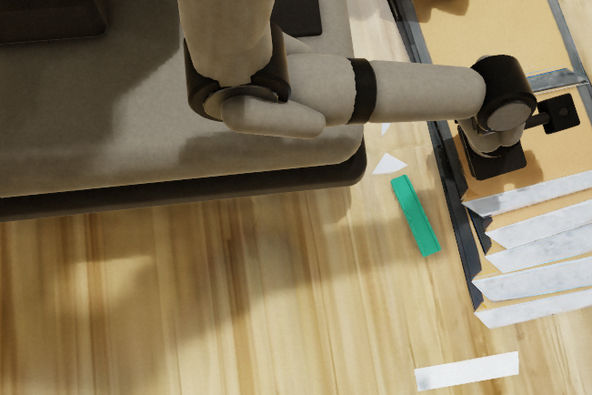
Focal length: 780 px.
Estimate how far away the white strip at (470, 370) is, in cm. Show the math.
True size: about 13.2 cm
Endpoints: (416, 380), (518, 362)
Size in pixels = sqrt((518 - 416)^2 + (380 - 362)^2) = 104 px
Distance from the camera = focal length * true size / size in pixels = 780 * 13.2 / 104 = 99.0 cm
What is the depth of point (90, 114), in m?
0.841
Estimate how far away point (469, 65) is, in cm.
110.1
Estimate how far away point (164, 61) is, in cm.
86.7
